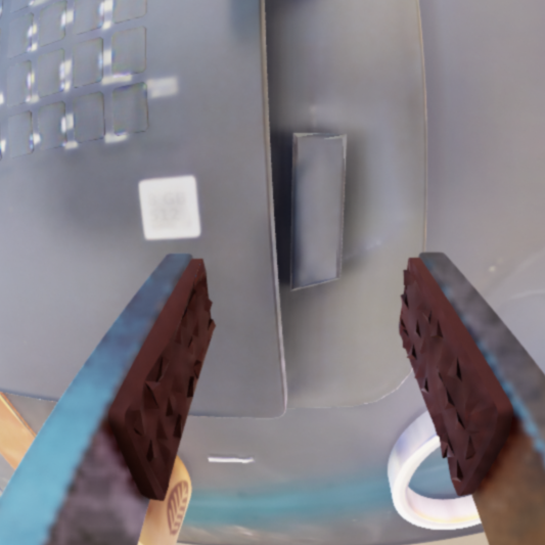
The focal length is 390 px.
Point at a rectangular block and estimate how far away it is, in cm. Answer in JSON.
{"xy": [314, 265], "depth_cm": 12.6}
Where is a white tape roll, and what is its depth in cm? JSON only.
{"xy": [413, 450], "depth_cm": 16.1}
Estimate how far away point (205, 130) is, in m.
0.107
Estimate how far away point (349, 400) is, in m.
0.151
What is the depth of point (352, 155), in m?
0.123
